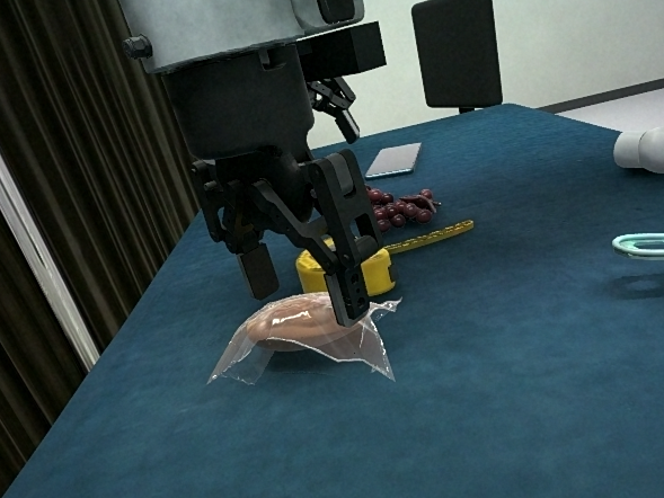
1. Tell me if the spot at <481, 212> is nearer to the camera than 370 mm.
No.
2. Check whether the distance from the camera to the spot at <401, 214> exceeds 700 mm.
No.
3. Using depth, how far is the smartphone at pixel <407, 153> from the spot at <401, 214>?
Around 290 mm.
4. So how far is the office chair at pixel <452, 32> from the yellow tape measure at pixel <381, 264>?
Around 1649 mm.
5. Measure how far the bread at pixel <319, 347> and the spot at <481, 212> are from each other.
Around 288 mm.
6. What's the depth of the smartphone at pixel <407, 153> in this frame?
Around 792 mm.
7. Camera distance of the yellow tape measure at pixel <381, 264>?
Around 394 mm.
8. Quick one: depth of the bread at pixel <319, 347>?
Around 295 mm.
